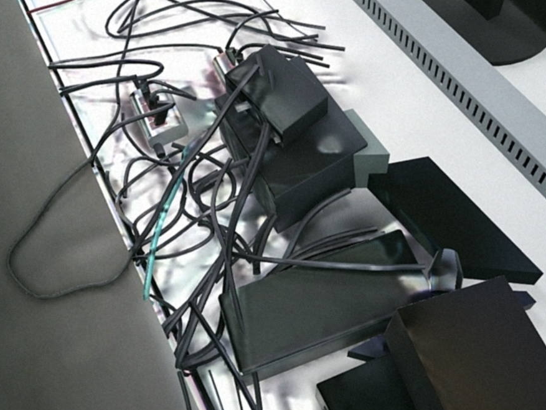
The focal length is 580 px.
Depth of the spot at <81, 338> from the viewer?
A. 0.300 metres B. 0.588 metres
Answer: B
Q: distance between the spot at <527, 151> and the spot at <0, 14>?
A. 0.747 metres B. 1.231 metres
Answer: A
Less than 0.9 metres from the camera: is that where the spot at <364, 223> is?
A. Yes B. No
Answer: A
closest to cam between the spot at <0, 14> and the spot at <111, 303>?
A. the spot at <0, 14> B. the spot at <111, 303>
Answer: B
If I'm looking through this camera, how far away is the spot at <472, 146>?
A. 0.346 metres B. 0.174 metres C. 0.688 metres
Answer: C
